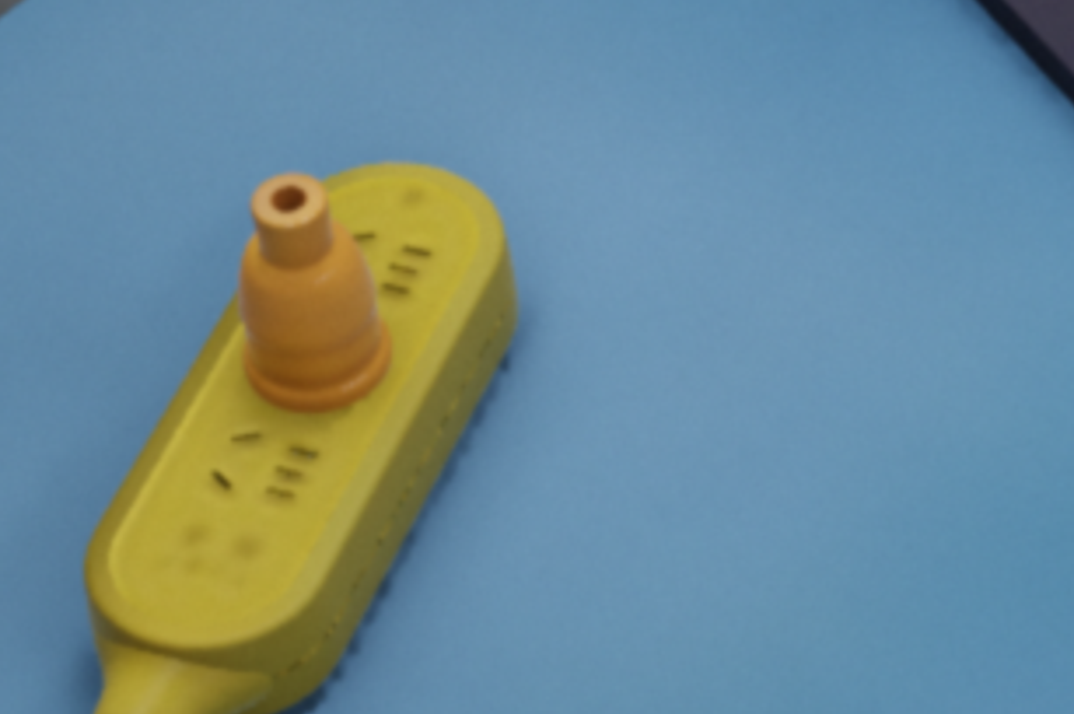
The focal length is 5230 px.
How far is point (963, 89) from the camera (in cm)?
132.9
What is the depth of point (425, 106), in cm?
132.9
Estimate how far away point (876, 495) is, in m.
1.234
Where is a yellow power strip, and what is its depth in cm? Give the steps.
Location: (271, 589)
Edges: (168, 407), (405, 537)
Size in the image = √((405 - 168)² + (537 - 407)²) = 270 px
Real size ≈ 6.3 cm
Distance = focal length × real size / size in the image = 5230 × 6.3 / 270 = 122.0 cm
